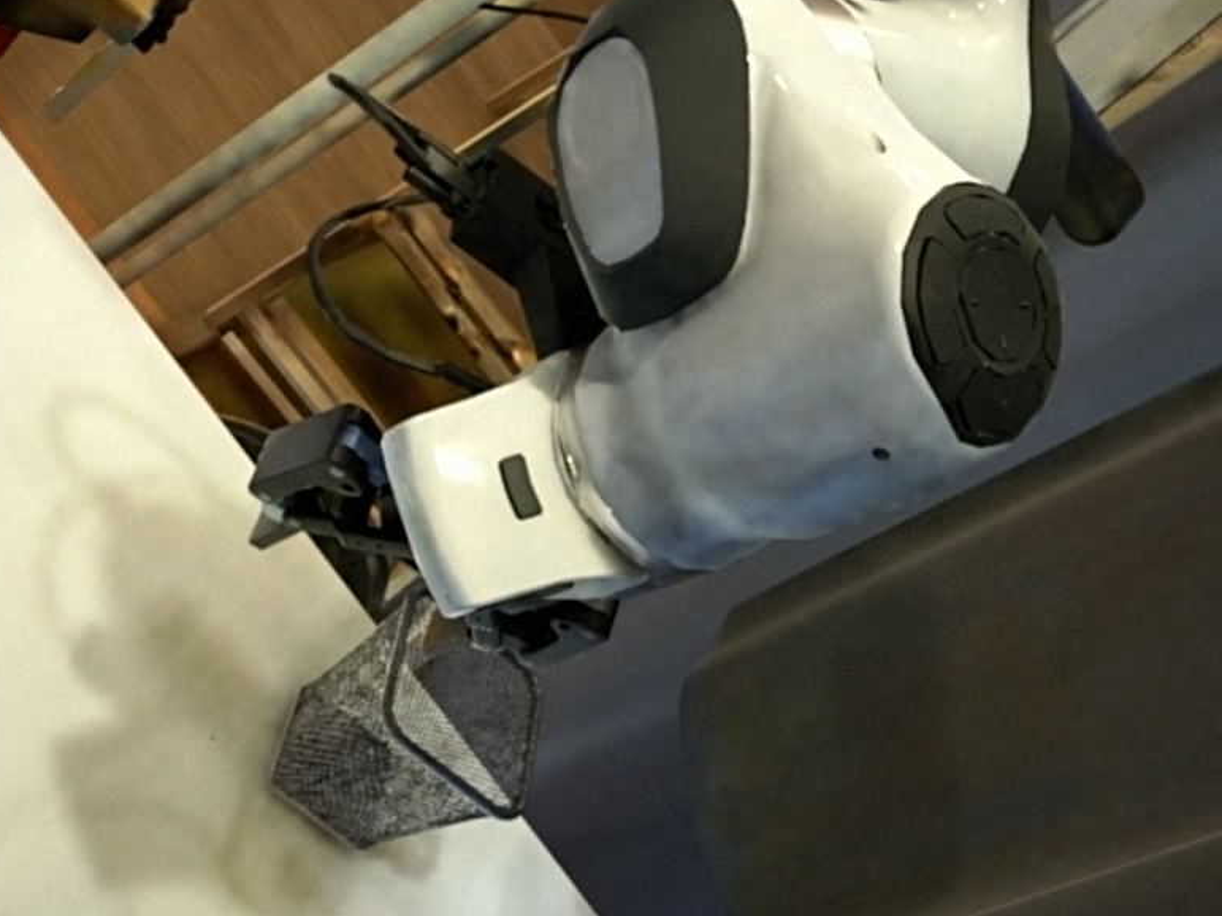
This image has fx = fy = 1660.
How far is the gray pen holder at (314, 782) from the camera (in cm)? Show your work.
Actual size: about 13.1 cm
Edges: (326, 670), (519, 815)
Size in the image = sqrt((519 - 326)^2 + (815 - 670)^2) = 241 px
Depth = focal length * actual size / size in the image = 1660 * 13.1 / 241 = 90.2 cm
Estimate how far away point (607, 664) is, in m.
1.60
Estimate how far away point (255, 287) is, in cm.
206.8
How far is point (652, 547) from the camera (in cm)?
51.7
